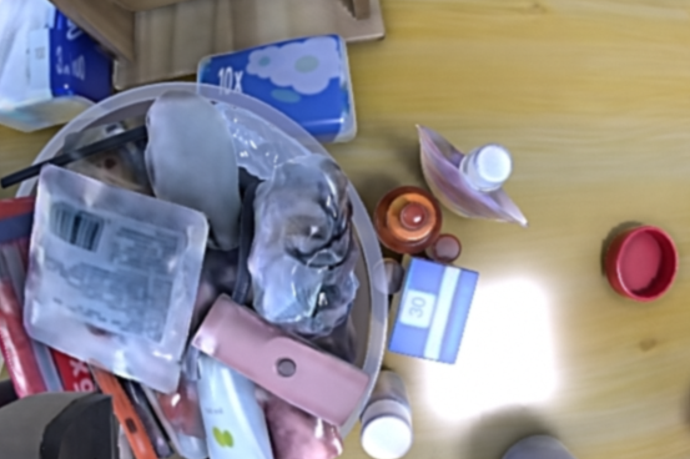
Longest visible extent of the crumpled packet seen at <307, 243> (cm)? Number only. Answer: 8.9
Edge to edge, how wide is the crumpled packet seen at <307, 243> (cm)? Number only. Answer: 5.1
Please tell me the depth of the printed packet seen at <127, 278> as seen from the camera. Report lengths in cm. Number only. Answer: 20.7
